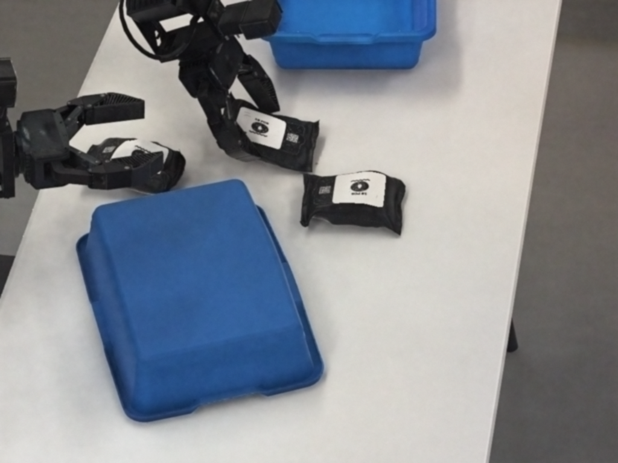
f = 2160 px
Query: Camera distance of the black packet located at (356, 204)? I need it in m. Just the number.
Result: 2.66
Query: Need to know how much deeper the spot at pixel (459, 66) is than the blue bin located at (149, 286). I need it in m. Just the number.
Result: 0.41
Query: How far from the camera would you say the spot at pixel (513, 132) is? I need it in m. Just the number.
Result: 2.80
